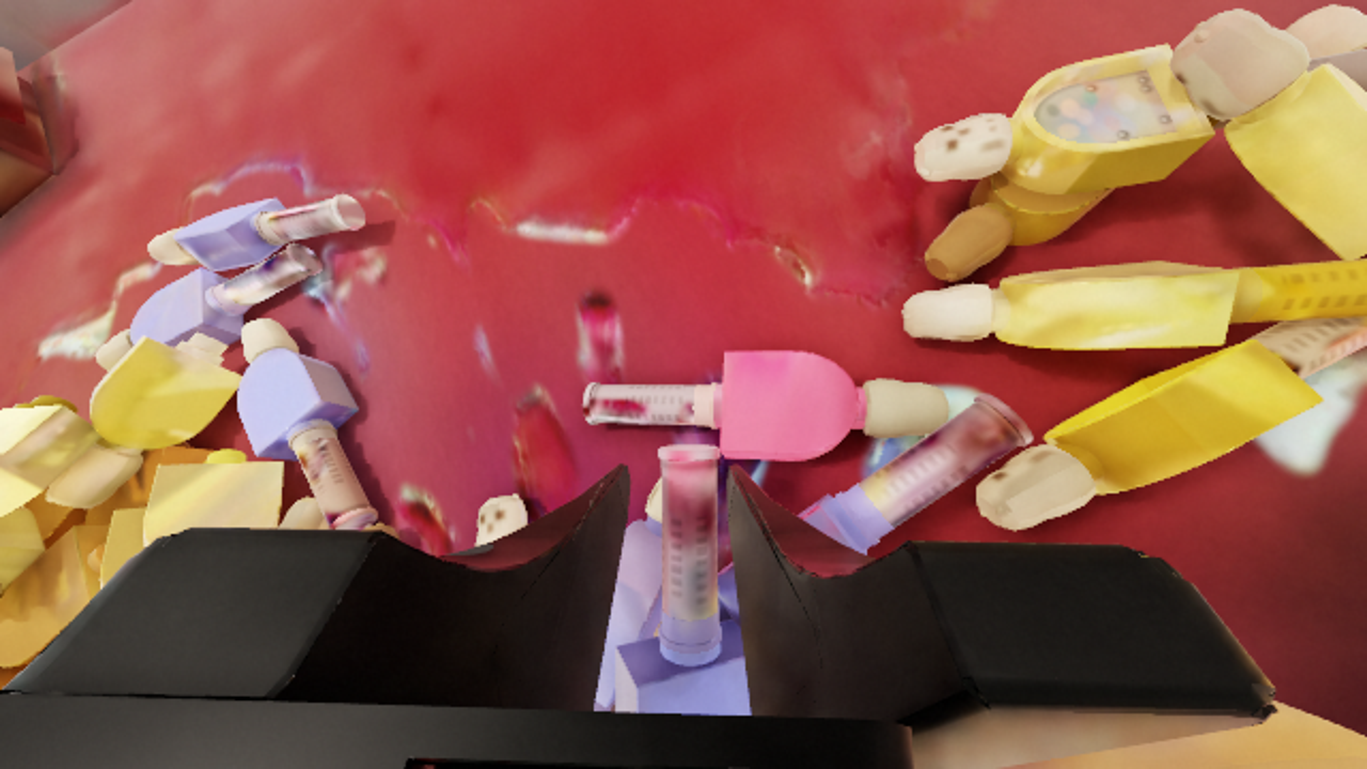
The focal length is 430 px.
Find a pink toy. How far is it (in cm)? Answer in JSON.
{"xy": [787, 383], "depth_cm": 20.3}
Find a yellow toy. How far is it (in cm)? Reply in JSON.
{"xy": [165, 387], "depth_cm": 26.9}
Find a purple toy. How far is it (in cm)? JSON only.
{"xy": [210, 246], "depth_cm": 30.0}
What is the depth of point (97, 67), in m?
0.491
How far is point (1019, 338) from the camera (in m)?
0.186
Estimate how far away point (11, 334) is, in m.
0.382
